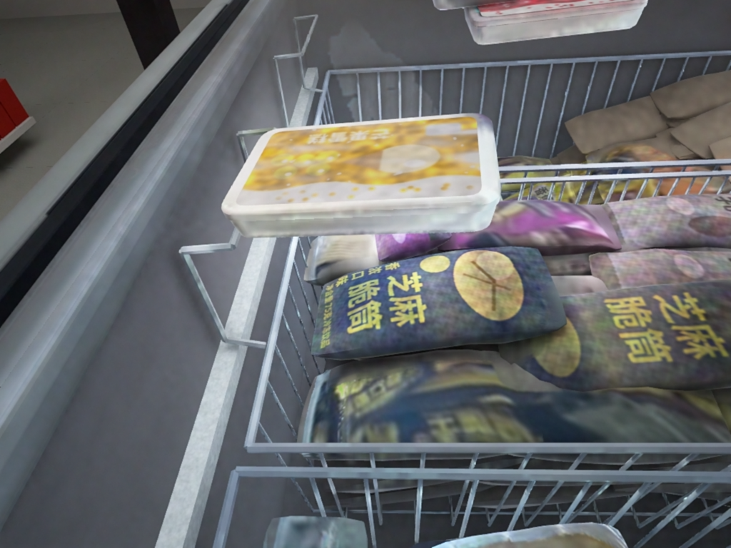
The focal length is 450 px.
Tell me the distance between the surface at x=490, y=200 and the glass-topped case at x=135, y=110.

Straight line: 22.7 centimetres.

Estimate the distance that separates the surface at x=233, y=205 and the surface at x=465, y=177.

Estimated: 8.1 centimetres.

Can you tell me which is farther away, the surface at x=490, y=200 or the glass-topped case at x=135, y=110?

That's the glass-topped case at x=135, y=110.

Which sits closer to the camera, the surface at x=297, y=130 or the surface at x=465, y=177, in this frame?

Looks like the surface at x=465, y=177.

What distance separates the surface at x=265, y=145 from the camera?

18.7 centimetres or so.

What's the depth of the surface at x=233, y=205 in this frame?

About 15.9 centimetres.

